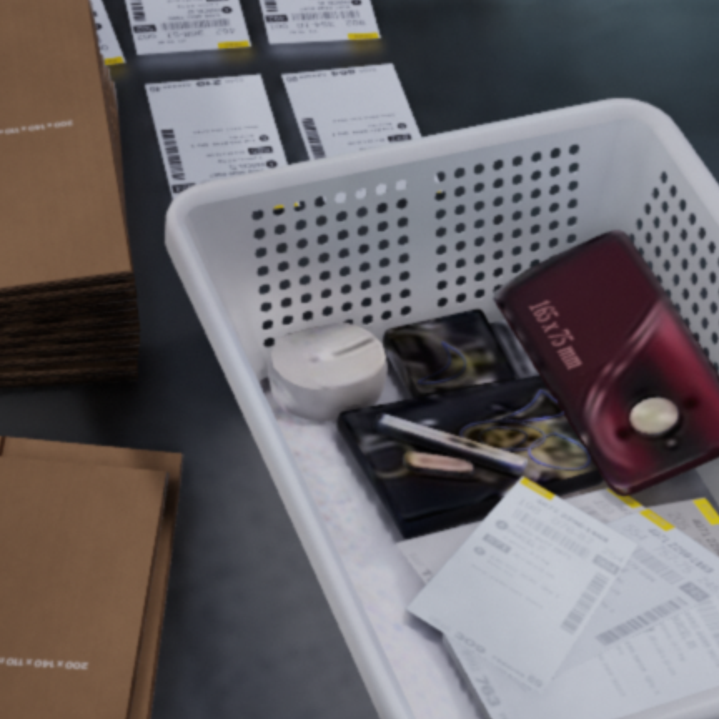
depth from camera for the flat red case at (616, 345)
About 106.4 centimetres from the camera.
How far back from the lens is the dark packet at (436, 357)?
That's 108.3 centimetres.
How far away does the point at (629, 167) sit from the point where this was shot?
Its depth is about 109.8 centimetres.
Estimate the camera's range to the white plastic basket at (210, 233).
The depth is 102.6 centimetres.
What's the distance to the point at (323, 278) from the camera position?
115.4 centimetres from the camera.
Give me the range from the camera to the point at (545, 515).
I'd estimate 100.7 centimetres.
